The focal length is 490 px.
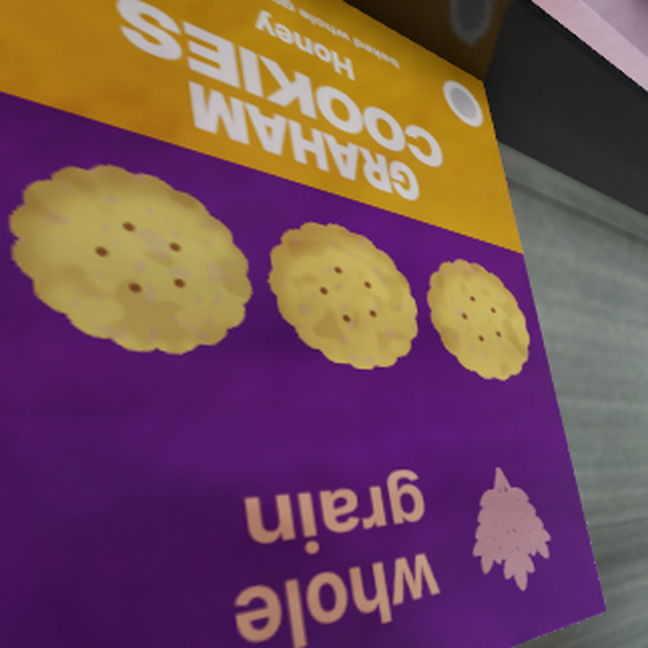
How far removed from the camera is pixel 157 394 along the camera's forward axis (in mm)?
93

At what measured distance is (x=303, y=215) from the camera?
0.423ft

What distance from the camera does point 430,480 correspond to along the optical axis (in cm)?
10.6

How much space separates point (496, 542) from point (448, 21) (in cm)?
15.0

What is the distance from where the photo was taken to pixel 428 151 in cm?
16.3

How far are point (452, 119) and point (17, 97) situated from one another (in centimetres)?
11.5

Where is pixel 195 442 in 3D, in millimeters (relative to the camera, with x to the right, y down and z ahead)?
(-22, 24, 91)

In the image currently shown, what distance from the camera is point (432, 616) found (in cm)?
8.8

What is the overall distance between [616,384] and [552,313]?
0.261 feet

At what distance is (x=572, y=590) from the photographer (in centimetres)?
10.5

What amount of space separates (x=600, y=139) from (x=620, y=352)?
0.142m

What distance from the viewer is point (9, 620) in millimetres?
68

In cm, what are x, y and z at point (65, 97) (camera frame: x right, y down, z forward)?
(-4.3, -3.4, 11.8)

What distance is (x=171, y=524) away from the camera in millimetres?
82

